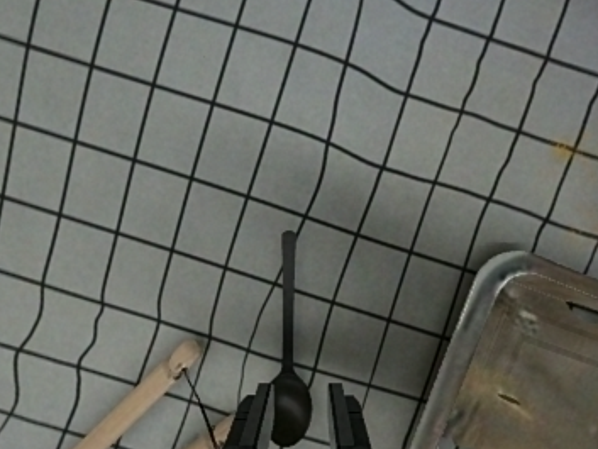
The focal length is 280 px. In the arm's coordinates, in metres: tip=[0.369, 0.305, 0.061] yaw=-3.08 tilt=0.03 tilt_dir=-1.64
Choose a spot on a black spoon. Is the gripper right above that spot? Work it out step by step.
Black spoon: pixel (297, 424)
Spot straight below the gripper: (303, 347)
Offset right in the picture ≈ -0.004 m
Offset up in the picture ≈ -0.048 m
Picture right, in the arm's axes = (cos(yaw), sin(yaw)) = (cos(-3.08), sin(-3.08)) = (-0.998, -0.062)
Picture up, in the arm's axes = (-sin(yaw), cos(yaw)) = (0.062, -0.998)
Move = offset right · picture right + offset up · picture up = -0.004 · (-0.998, -0.062) + (-0.048) · (0.062, -0.998) = (0.001, 0.048) m
New position = tip + move = (0.369, 0.305) + (0.001, 0.048) = (0.370, 0.353) m
Length of the move = √(0.001² + 0.048²) = 0.048 m
Lined up (within 0.02 m)? 0.048 ≥ 0.02, so no
